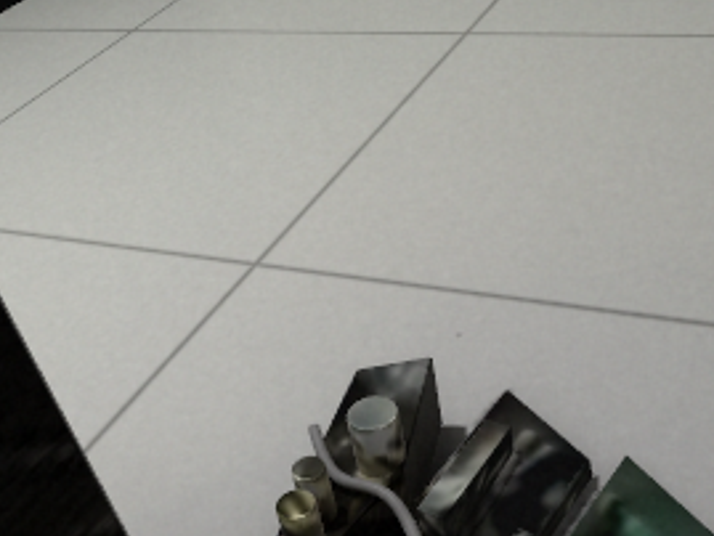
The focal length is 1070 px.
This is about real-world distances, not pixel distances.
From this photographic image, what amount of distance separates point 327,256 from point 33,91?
20.34 inches

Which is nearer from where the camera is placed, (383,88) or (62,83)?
(383,88)

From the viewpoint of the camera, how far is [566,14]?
1.035 meters

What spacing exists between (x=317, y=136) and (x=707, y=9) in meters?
0.377

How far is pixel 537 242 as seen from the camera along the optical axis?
2.340 ft

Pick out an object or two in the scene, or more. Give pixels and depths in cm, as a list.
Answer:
- grey cord [314,433]: 51.8 cm

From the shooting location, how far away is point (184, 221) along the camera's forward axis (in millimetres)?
819

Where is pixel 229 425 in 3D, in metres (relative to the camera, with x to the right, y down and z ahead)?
(-0.073, 0.090, 0.606)

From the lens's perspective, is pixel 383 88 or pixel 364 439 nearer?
pixel 364 439

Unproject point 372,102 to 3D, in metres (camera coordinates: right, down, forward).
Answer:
(0.013, -0.144, 0.944)

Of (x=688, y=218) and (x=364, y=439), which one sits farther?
(x=688, y=218)

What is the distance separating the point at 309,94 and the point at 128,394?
1.378 ft

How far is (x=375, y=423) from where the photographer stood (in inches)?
19.04

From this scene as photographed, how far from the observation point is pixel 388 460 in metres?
0.492

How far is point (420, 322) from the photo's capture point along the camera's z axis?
660 mm

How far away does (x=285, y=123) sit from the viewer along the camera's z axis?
3.078 feet

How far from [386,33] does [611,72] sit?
0.256m

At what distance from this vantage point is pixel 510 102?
897 mm
